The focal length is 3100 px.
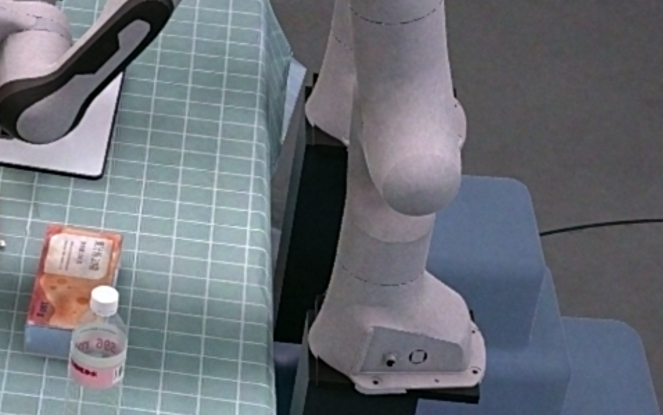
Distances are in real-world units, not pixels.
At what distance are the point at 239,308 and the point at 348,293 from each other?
19.4cm

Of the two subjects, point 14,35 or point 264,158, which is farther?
point 264,158

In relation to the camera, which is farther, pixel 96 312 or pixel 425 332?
pixel 425 332

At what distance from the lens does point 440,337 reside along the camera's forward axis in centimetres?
382.7

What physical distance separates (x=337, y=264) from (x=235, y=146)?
1.491 ft

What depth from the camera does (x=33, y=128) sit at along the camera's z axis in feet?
11.723

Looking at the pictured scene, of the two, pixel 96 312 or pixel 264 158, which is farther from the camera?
pixel 264 158

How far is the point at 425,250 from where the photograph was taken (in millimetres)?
3778

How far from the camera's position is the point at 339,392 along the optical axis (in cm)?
385.7

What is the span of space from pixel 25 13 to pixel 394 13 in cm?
43.6

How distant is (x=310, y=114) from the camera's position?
168.28 inches

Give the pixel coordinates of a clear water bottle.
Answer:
[97,412]

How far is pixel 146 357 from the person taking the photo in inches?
150.87

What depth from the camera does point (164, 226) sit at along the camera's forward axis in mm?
4048

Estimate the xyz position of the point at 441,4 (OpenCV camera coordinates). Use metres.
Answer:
(0.127, -0.233, 3.573)

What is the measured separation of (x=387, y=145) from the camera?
142.00 inches

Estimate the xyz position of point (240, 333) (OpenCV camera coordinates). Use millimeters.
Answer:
(-114, 158, 3894)

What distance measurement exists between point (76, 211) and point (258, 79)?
16.56 inches
